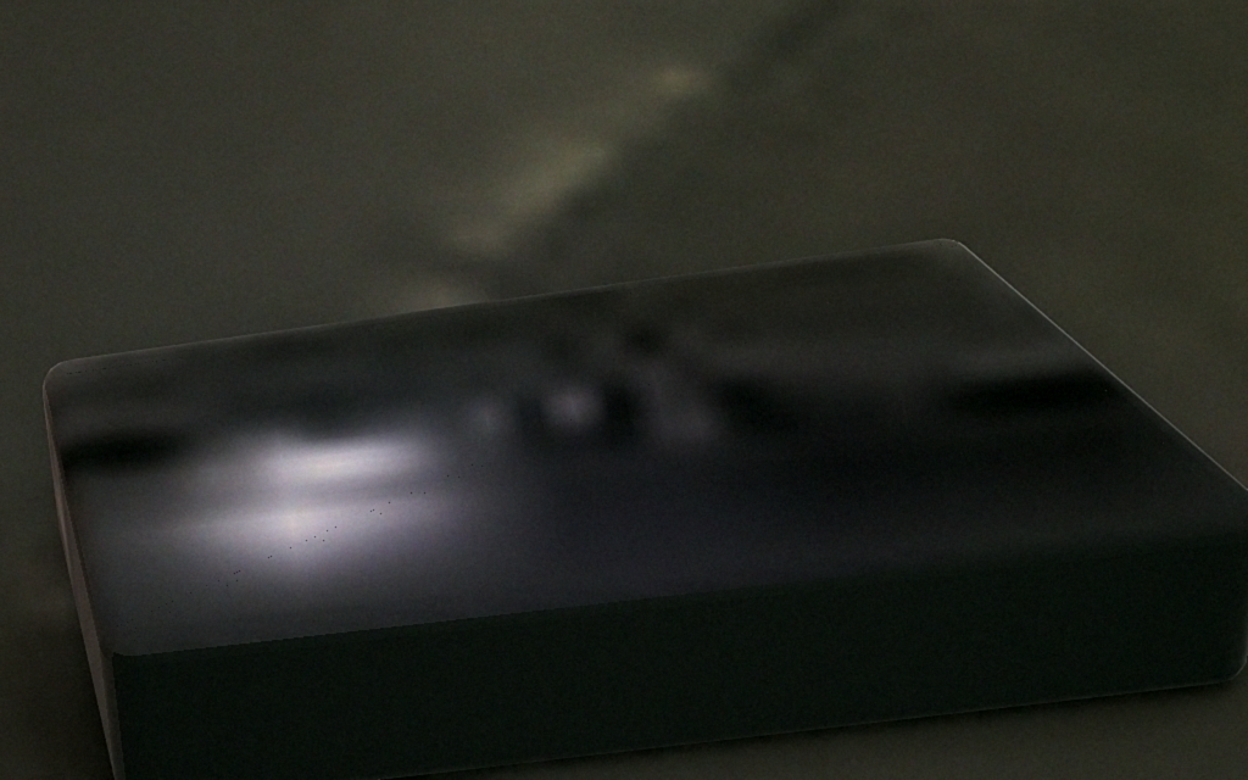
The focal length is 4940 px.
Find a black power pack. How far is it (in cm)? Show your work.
Pixel: (729, 529)
Edges: (69, 577), (1197, 447)
Size in the image = sqrt((1197 - 69)**2 + (577 - 447)**2) = 1135 px
True size ~ 13.5 cm
Depth = focal length * true size / size in the image = 4940 * 13.5 / 1135 = 58.8 cm
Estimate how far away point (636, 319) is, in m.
0.605
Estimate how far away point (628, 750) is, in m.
0.594
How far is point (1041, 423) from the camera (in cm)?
59.3
